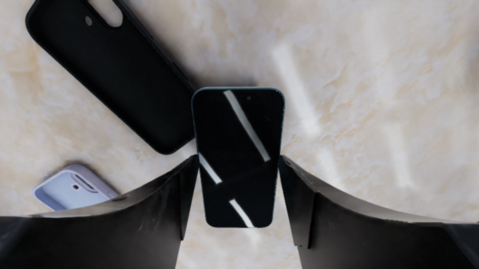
How much is the width of the black phone at pixel (247, 116)? Give it in inches.
Answer:
~2.8 inches.
Which sits further from the lens, the black phone case at pixel (127, 78) or the black phone at pixel (247, 116)?
Answer:
The black phone case.
